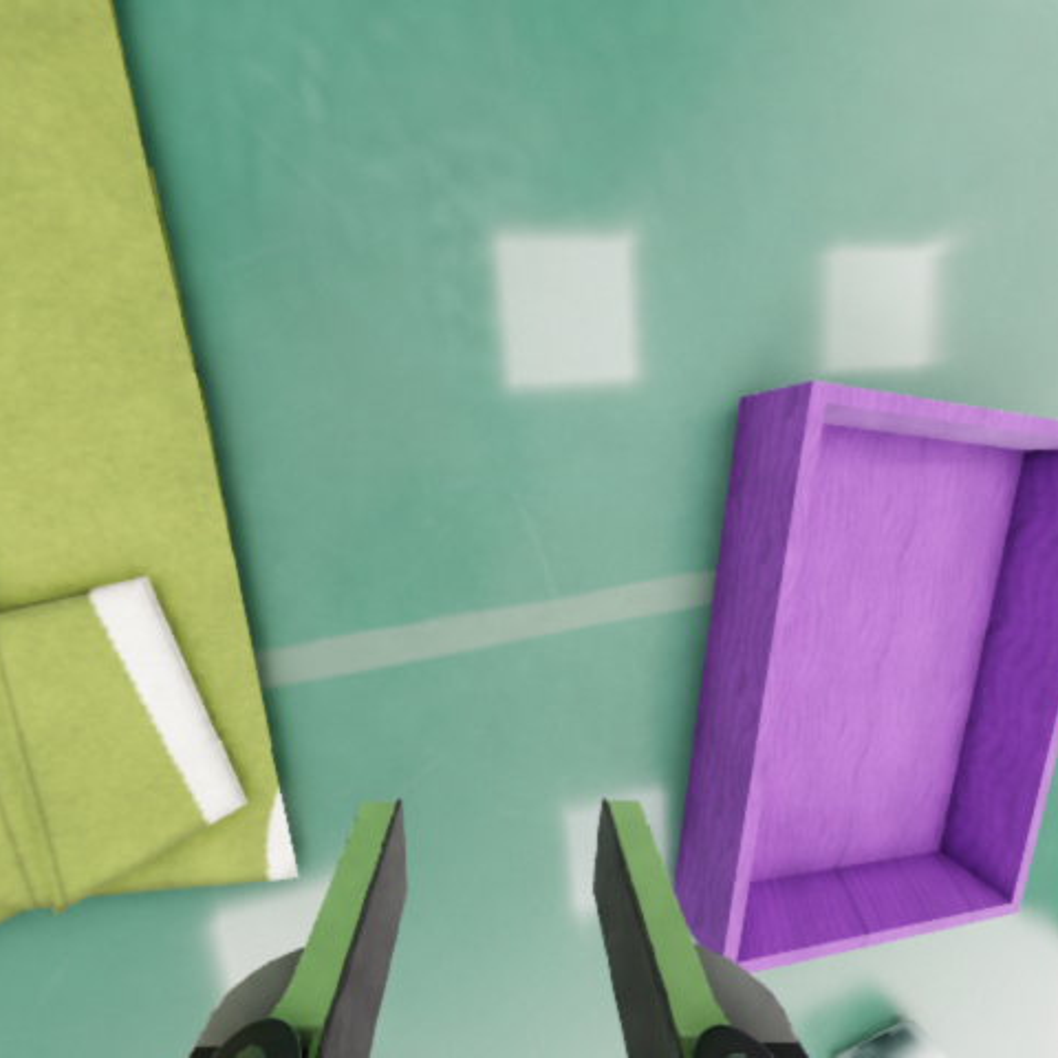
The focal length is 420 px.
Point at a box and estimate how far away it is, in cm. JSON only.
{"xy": [840, 810], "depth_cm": 25.2}
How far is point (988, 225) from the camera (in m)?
0.23
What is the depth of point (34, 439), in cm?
14.0
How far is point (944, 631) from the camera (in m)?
0.25
